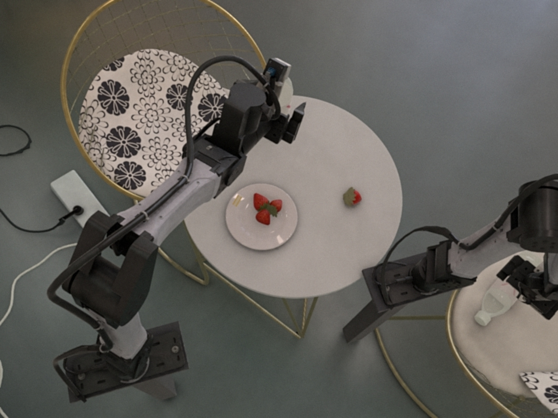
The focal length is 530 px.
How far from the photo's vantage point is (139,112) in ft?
4.599

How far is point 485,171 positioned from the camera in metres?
2.057

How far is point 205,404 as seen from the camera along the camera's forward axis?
5.395 feet

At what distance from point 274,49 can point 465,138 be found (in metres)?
0.866

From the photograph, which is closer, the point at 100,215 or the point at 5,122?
the point at 100,215

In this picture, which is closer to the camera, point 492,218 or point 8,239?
point 8,239

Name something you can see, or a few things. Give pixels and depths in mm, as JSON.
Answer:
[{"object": "gold wire chair", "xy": [90, 18], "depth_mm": 1250}, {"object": "white power strip", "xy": [68, 184], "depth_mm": 1860}, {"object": "red strawberry", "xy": [354, 198], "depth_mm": 1166}]

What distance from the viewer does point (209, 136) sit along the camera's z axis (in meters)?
0.838

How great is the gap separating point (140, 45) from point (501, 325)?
5.626 ft

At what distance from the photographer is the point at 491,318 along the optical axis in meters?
1.308

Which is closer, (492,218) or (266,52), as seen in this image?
(492,218)

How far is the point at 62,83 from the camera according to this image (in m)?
1.239

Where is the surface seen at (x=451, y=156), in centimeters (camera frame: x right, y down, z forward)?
(68.2, -20.9, 207.3)

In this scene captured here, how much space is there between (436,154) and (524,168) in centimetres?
35.4

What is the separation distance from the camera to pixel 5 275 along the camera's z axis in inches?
69.10

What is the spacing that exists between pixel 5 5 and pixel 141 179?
1.396 m

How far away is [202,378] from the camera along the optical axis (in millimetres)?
1674

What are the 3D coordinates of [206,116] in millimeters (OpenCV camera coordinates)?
(-201, -257, 1466)
